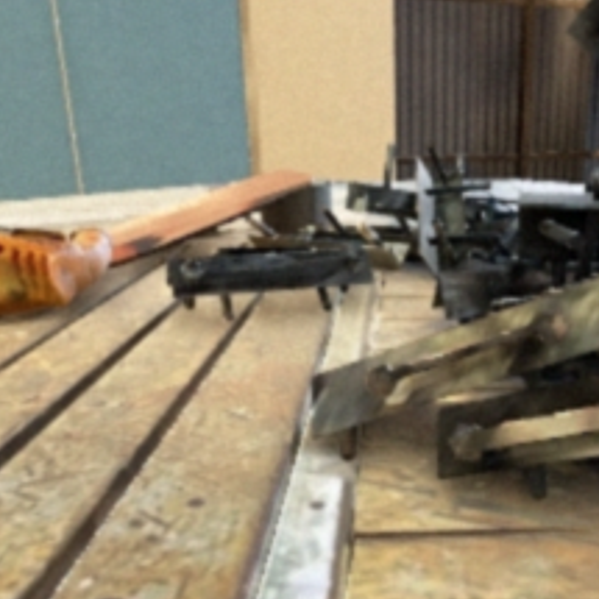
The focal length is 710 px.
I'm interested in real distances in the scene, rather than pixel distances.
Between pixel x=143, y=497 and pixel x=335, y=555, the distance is 3.5 inches.
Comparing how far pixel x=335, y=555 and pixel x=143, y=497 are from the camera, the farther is pixel x=143, y=497.
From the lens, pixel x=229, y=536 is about 10.1 inches away.
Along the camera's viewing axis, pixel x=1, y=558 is 10.1 inches out.
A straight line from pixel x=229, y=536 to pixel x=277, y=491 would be 1.3 inches long.
